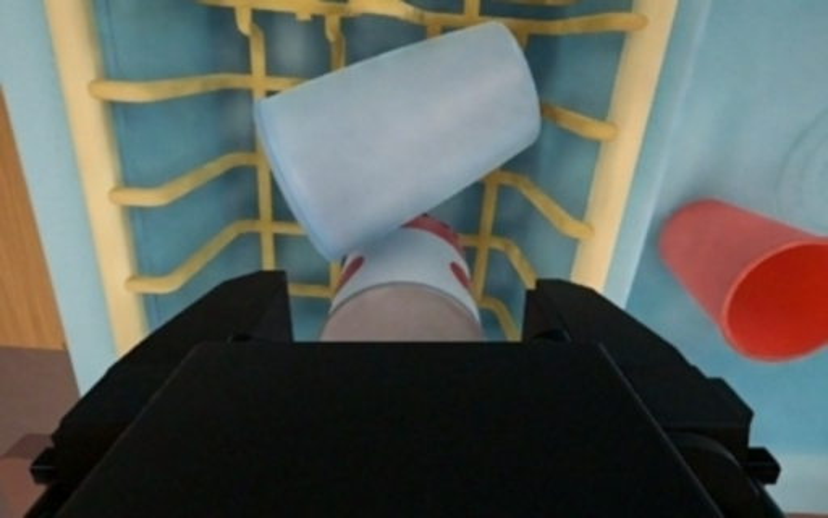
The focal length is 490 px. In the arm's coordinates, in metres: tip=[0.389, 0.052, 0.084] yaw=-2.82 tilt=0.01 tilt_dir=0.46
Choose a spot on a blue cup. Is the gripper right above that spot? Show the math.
Blue cup: pixel (356, 178)
Going straight down, the gripper lands at: (407, 294)
Error right in the picture ≈ -0.013 m
Error up in the picture ≈ 0.027 m
Picture right, in the arm's axes = (cos(yaw), sin(yaw)) = (cos(-2.82), sin(-2.82)) = (-0.949, -0.316)
Picture up, in the arm's axes = (-sin(yaw), cos(yaw)) = (0.316, -0.949)
Move = error right * picture right + error up * picture up = -0.013 * (-0.949, -0.316) + 0.027 * (0.316, -0.949) = (0.021, -0.022) m
Goal = tip + move = (0.389, 0.052) + (0.021, -0.022) = (0.410, 0.030) m
Length of the move = sqrt(0.021^2 + (-0.022)^2) = 0.030 m
Lined up (within 0.02 m)? 0.030 >= 0.02, so no
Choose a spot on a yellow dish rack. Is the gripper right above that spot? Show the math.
Yellow dish rack: pixel (623, 141)
Going straight down, the gripper lands at: (407, 294)
Error right in the picture ≈ 0.050 m
Error up in the picture ≈ 0.036 m
Picture right, in the arm's axes = (cos(yaw), sin(yaw)) = (cos(-2.82), sin(-2.82)) = (-0.949, -0.316)
Picture up, in the arm's axes = (-sin(yaw), cos(yaw)) = (0.316, -0.949)
Move = error right * picture right + error up * picture up = 0.050 * (-0.949, -0.316) + 0.036 * (0.316, -0.949) = (-0.036, -0.050) m
Goal = tip + move = (0.389, 0.052) + (-0.036, -0.050) = (0.353, 0.002) m
Length of the move = sqrt((-0.036)^2 + (-0.050)^2) = 0.062 m
Lined up (within 0.02 m)? 0.062 >= 0.02, so no
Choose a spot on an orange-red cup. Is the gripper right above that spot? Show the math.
Orange-red cup: pixel (752, 313)
Going straight down, the gripper lands at: (407, 294)
Error right in the picture ≈ 0.117 m
Error up in the picture ≈ -0.027 m
Picture right, in the arm's axes = (cos(yaw), sin(yaw)) = (cos(-2.82), sin(-2.82)) = (-0.949, -0.316)
Picture up, in the arm's axes = (-sin(yaw), cos(yaw)) = (0.316, -0.949)
Move = error right * picture right + error up * picture up = 0.117 * (-0.949, -0.316) + (-0.027) * (0.316, -0.949) = (-0.120, -0.011) m
Goal = tip + move = (0.389, 0.052) + (-0.120, -0.011) = (0.269, 0.041) m
Length of the move = sqrt((-0.120)^2 + (-0.011)^2) = 0.121 m
Lined up (within 0.02 m)? 0.121 >= 0.02, so no
